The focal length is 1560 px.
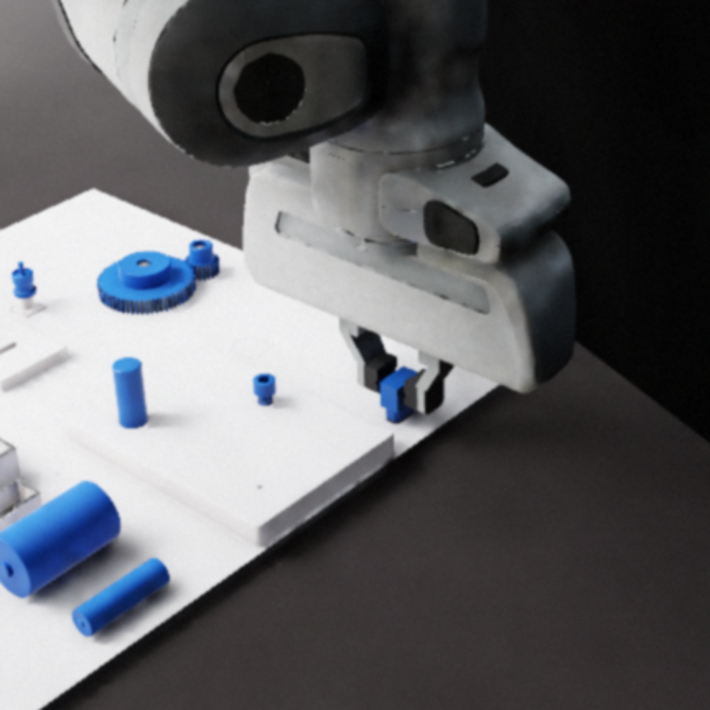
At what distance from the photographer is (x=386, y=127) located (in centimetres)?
73.4

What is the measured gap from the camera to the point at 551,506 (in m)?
0.810

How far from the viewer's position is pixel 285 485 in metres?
0.798

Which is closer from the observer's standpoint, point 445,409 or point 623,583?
point 623,583

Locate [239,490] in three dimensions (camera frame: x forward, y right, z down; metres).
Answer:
(0.796, -0.059, 0.069)

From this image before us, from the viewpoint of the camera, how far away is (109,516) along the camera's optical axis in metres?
0.766

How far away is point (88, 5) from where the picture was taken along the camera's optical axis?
73.7cm

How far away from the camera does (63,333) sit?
3.145 ft

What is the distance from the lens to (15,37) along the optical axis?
1417 millimetres

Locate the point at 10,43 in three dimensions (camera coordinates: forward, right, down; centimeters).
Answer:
(140.3, -31.0, -28.0)

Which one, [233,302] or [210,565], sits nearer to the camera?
[210,565]

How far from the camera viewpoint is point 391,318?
2.674ft

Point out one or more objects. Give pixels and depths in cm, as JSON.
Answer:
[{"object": "blue cylinder", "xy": [122, 366], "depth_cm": 83.2}, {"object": "thin blue battery", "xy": [155, 570], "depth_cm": 74.5}, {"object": "large blue battery", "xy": [43, 531], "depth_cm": 74.4}, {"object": "large blue gear", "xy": [167, 279], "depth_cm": 98.8}]

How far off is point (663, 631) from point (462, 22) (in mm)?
298

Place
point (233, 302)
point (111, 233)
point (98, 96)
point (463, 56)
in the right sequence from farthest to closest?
1. point (98, 96)
2. point (111, 233)
3. point (233, 302)
4. point (463, 56)

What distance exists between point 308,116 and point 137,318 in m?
0.316

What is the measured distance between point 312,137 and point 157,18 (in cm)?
8.6

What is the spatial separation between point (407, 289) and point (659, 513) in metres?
0.174
